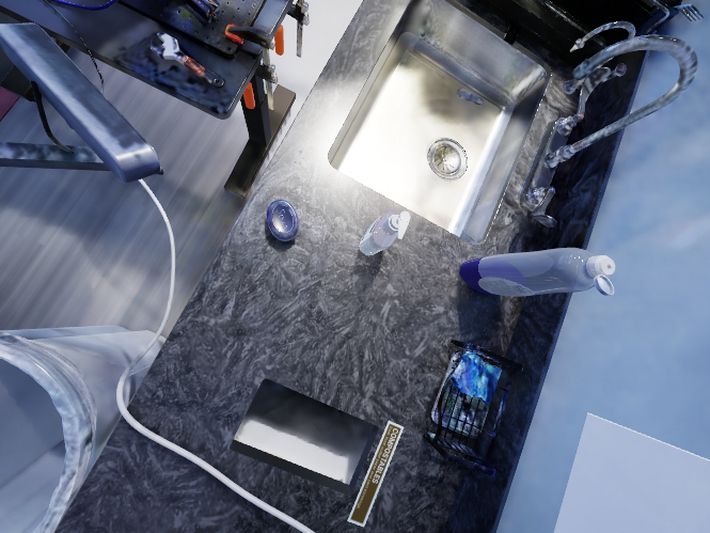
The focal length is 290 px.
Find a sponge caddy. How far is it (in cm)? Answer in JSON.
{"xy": [483, 353], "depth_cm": 51.6}
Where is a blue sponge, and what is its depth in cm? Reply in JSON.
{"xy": [482, 374], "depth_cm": 54.2}
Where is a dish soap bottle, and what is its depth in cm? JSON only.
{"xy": [522, 266], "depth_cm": 45.7}
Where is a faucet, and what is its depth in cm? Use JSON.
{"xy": [547, 160], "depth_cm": 66.5}
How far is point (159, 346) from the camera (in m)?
1.122
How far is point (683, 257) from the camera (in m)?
0.423
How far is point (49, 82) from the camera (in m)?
0.242
